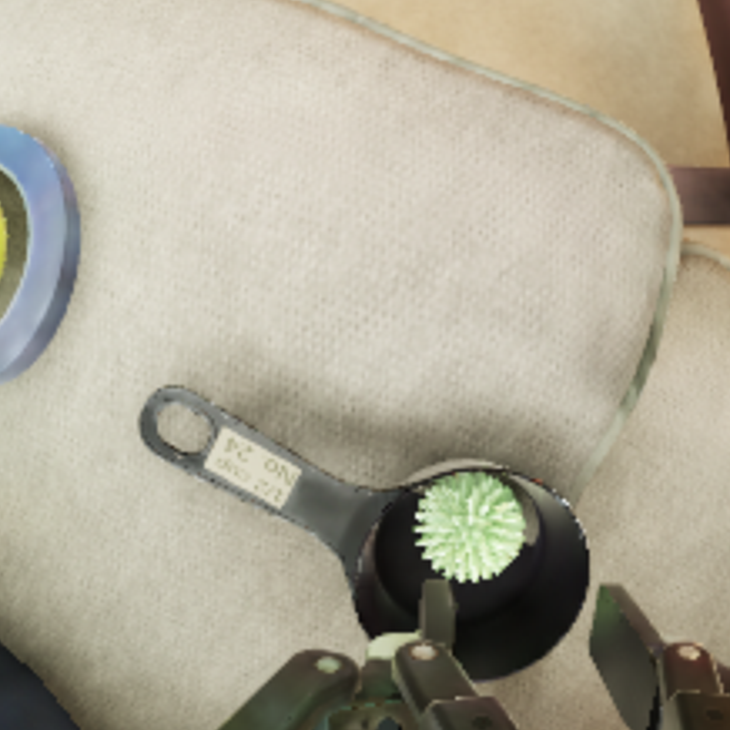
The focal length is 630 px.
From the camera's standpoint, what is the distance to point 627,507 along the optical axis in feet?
0.89

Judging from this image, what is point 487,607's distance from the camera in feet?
0.80

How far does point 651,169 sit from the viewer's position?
21.6 cm

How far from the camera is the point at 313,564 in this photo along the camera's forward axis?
244 mm

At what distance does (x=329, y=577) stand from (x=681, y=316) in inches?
7.69

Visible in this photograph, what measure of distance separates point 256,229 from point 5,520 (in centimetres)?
16.9

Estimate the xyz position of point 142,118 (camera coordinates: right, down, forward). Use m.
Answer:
(-0.083, -0.095, 0.219)

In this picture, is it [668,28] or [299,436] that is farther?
[668,28]

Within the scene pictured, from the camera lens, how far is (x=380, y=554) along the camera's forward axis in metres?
0.24

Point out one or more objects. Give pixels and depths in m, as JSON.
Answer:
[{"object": "blue tape", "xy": [18, 162], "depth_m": 0.216}, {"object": "green spiky ball", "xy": [477, 514], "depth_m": 0.213}]

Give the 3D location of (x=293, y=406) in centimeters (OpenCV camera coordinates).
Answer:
(-2.5, 1.4, 22.3)

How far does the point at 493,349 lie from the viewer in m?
0.21

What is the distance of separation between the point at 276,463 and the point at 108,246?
0.10 metres

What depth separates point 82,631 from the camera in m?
0.25

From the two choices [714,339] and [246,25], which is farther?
[714,339]

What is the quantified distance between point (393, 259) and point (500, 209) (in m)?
0.04

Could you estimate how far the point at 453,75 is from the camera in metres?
0.22

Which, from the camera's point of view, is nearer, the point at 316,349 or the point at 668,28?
the point at 316,349
